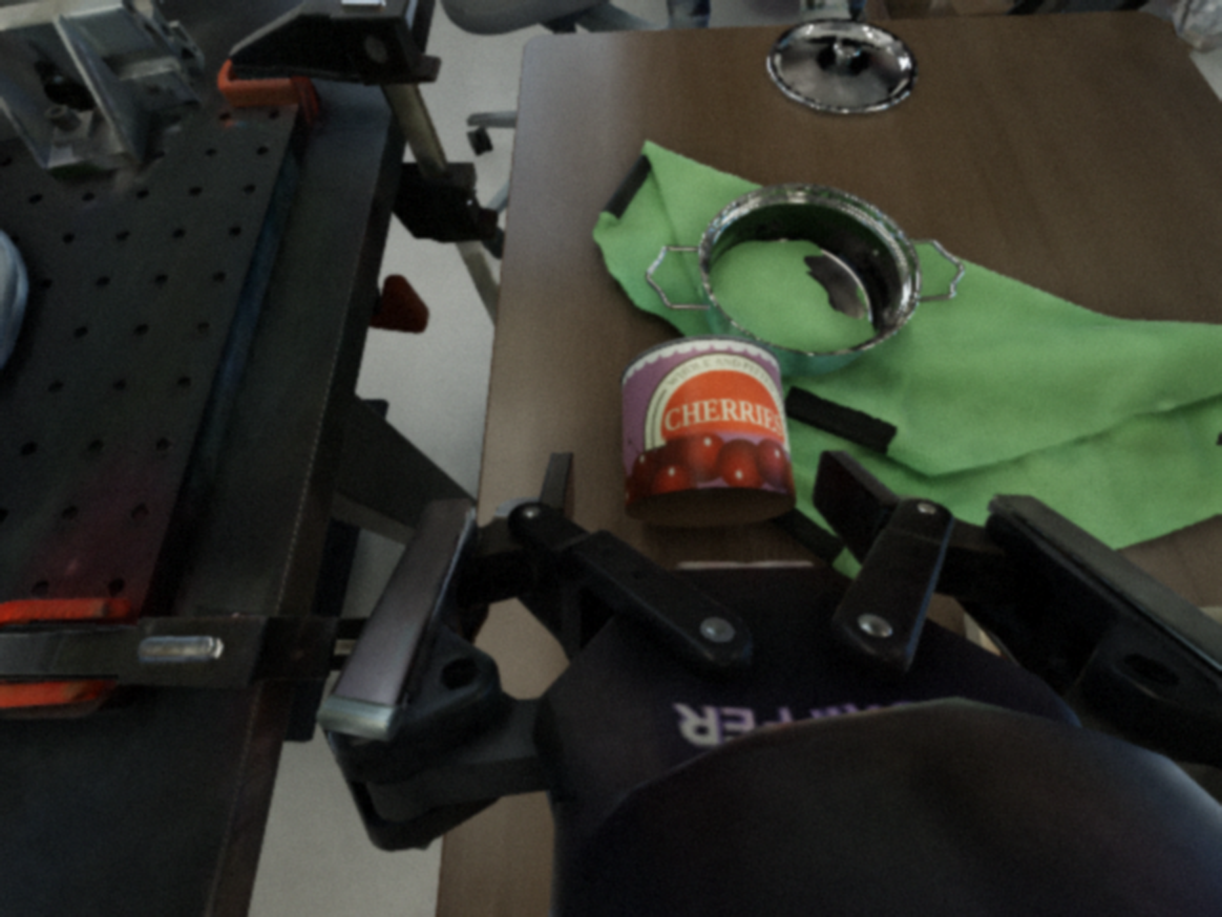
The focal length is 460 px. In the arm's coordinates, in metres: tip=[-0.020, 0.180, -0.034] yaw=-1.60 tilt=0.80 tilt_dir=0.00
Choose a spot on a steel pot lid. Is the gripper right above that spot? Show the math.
Steel pot lid: at (869, 73)
Where the gripper would land: (678, 489)
Offset right in the image ≈ 0.144 m
Offset up in the image ≈ 0.284 m
Image right, in the arm's axes = (cos(yaw), sin(yaw)) = (cos(-1.60), sin(-1.60)) = (-0.029, -1.000)
Image up, in the arm's axes = (-sin(yaw), cos(yaw)) = (1.000, -0.029)
Move = offset right × image right + offset up × image up = 0.144 × (-0.029, -1.000) + 0.284 × (1.000, -0.029) = (0.280, -0.152) m
Goal = tip + move = (-0.020, 0.180) + (0.280, -0.152) = (0.260, 0.028) m
Distance to move = √(0.280² + (-0.152)²) = 0.319 m
Lined up (within 0.02 m)? 0.319 ≥ 0.02, so no
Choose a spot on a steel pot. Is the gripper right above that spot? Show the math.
Steel pot: at (772, 216)
Where the gripper would land: (678, 489)
Offset right in the image ≈ 0.056 m
Offset up in the image ≈ 0.142 m
Image right, in the arm's axes = (cos(yaw), sin(yaw)) = (cos(-1.60), sin(-1.60)) = (-0.029, -1.000)
Image up, in the arm's axes = (-sin(yaw), cos(yaw)) = (1.000, -0.029)
Move = offset right × image right + offset up × image up = 0.056 × (-0.029, -1.000) + 0.142 × (1.000, -0.029) = (0.140, -0.060) m
Goal = tip + move = (-0.020, 0.180) + (0.140, -0.060) = (0.120, 0.120) m
Distance to move = √(0.140² + (-0.060)²) = 0.152 m
Lined up (within 0.02 m)? 0.152 ≥ 0.02, so no
